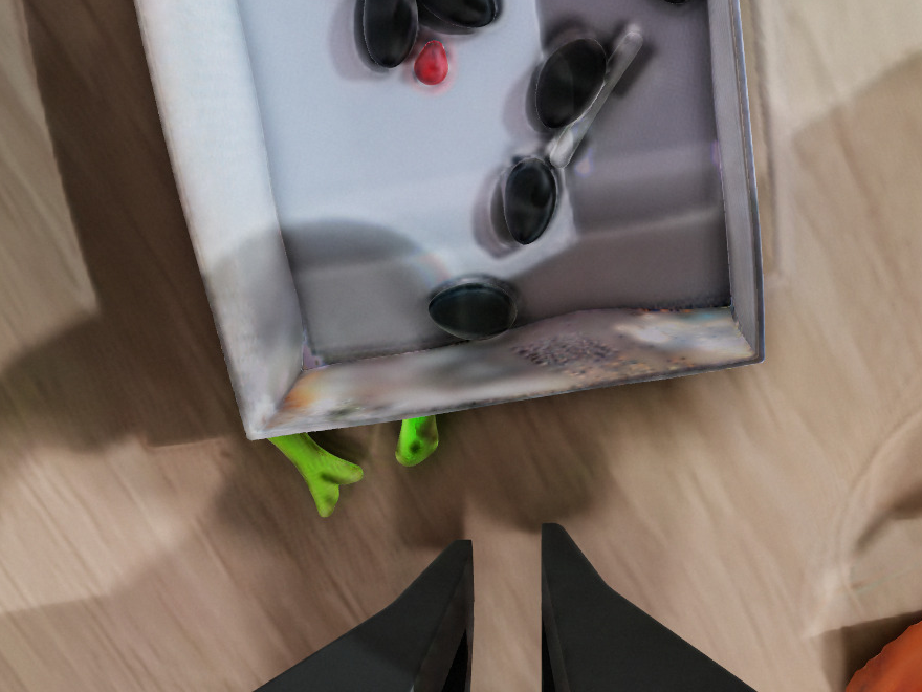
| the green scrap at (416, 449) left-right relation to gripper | left |
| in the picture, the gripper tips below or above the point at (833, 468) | below |
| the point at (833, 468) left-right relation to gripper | right |
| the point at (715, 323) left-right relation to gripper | right |
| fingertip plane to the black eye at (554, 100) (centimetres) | 1.4 |
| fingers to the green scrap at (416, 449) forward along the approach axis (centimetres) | 0.7 |
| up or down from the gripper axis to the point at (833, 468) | up |
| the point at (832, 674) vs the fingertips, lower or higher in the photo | lower |
